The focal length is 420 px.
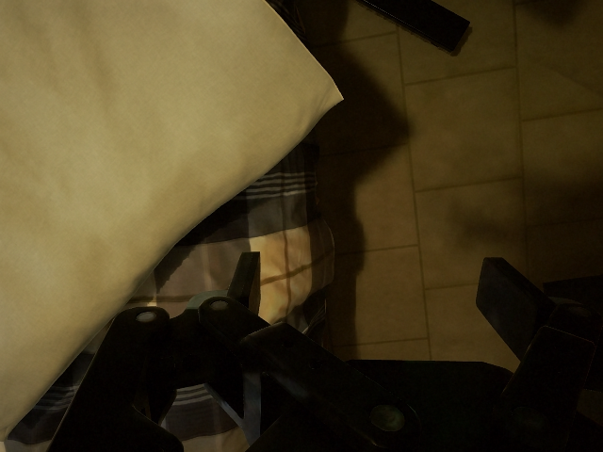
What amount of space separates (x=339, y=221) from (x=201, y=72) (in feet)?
2.827

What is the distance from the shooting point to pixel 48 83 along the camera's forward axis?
1.503ft

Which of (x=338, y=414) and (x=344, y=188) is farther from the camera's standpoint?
(x=344, y=188)

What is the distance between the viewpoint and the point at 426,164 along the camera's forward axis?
121.5cm

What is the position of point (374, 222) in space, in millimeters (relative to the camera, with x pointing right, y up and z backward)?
(222, 10, -1263)

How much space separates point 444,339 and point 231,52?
1.149 m

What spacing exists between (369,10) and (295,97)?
32.82 inches

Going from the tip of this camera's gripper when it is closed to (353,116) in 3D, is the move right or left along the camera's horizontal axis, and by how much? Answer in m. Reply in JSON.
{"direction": "right", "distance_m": 0.125}

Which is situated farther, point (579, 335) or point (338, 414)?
point (579, 335)

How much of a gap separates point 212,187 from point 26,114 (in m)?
0.222

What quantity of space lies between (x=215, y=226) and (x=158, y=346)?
0.509 meters

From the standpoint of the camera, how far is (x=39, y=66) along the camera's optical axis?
0.456 metres

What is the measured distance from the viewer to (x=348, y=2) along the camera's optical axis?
45.29 inches

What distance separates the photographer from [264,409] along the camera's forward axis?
0.315ft

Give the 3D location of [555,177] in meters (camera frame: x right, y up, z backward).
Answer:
(0.726, 0.139, -1.187)

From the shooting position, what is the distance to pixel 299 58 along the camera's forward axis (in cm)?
46.8

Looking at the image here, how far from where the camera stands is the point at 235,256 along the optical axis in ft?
2.065

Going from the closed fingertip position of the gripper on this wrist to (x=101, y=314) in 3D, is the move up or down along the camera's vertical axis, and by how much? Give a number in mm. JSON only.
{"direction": "down", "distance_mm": 96}

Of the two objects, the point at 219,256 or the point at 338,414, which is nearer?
the point at 338,414

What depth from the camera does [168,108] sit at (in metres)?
0.463

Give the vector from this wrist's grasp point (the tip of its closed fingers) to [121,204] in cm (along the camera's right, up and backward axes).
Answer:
(-23.4, 4.0, -30.3)

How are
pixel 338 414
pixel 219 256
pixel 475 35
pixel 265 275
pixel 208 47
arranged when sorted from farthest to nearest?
pixel 475 35
pixel 265 275
pixel 219 256
pixel 208 47
pixel 338 414

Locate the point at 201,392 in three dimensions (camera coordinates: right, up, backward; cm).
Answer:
(-15.5, -25.7, -64.1)

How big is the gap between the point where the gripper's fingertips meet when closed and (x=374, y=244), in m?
1.121

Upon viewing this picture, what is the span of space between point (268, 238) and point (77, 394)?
58.9 centimetres

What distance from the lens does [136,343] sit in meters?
0.097

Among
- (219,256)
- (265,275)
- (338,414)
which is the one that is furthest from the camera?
(265,275)
